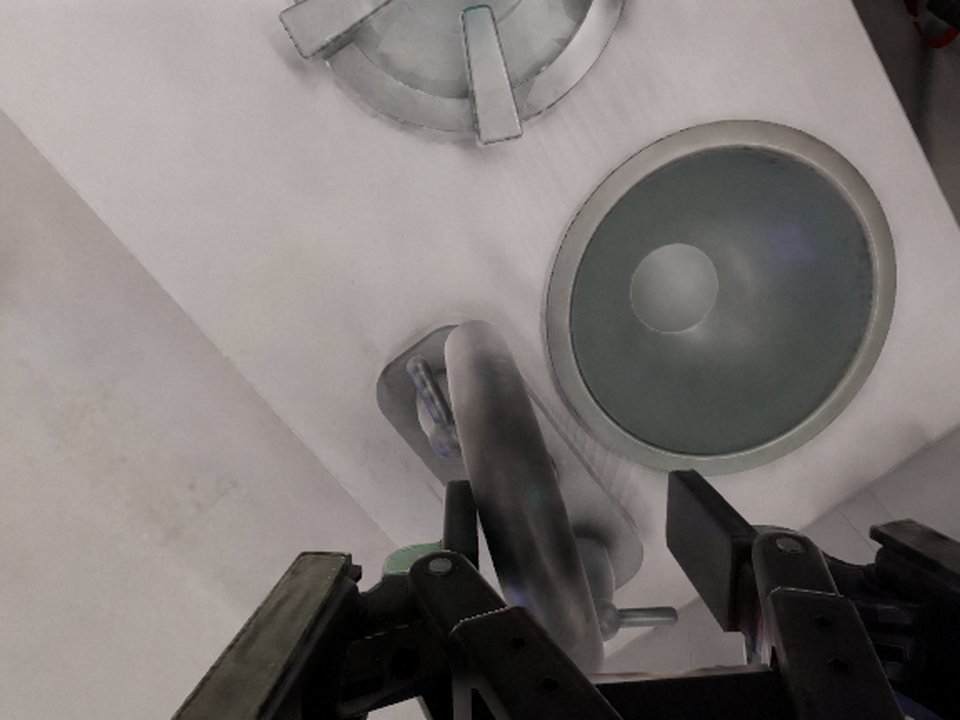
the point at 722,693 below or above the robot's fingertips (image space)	below
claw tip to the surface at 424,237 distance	150 millimetres
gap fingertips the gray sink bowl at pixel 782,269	234 millimetres
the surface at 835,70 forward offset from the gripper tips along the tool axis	131 millimetres
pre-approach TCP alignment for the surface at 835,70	135 millimetres right, then 132 millimetres up
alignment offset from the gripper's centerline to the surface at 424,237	41 millimetres left, then 63 millimetres up
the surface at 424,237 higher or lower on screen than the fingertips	higher
